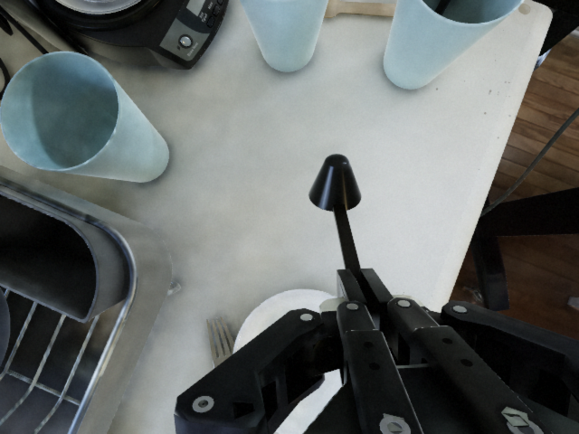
Say whether the blue cup at (54, 103) sits closer to the lens than the metal fork at (221, 354) does. Yes or no? Yes.
I'd like the distance from the camera to the black scoop at (331, 181). In centimeters, please. 20.3
Could you check if the point at (397, 362) is closer to the camera than 6.3 cm? Yes or no? No.
